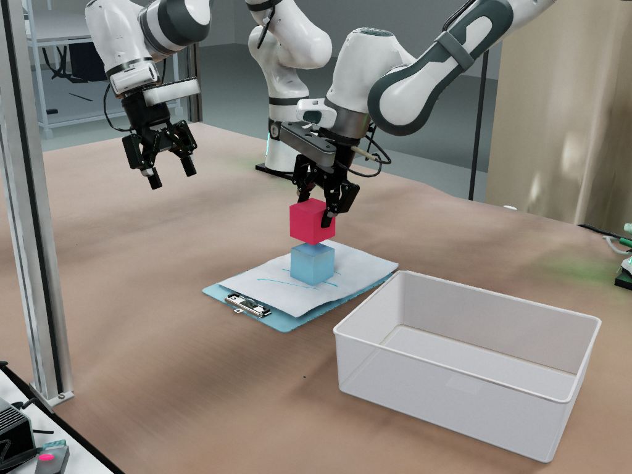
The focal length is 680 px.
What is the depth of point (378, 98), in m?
1.053
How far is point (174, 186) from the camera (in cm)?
185.3
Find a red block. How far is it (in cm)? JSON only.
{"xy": [308, 219], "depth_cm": 125.0}
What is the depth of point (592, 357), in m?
1.088
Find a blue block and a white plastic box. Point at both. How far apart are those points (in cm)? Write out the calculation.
Blue block: pixel (315, 261), depth ≈ 127.7 cm
White plastic box: pixel (445, 337), depth ≈ 113.0 cm
Difference across the image ≈ 24.5 cm
Depth difference = 127.7 − 113.0 = 14.7 cm
Total distance = √(difference across the image² + depth difference²) = √(24.5² + 14.7²) = 28.6 cm
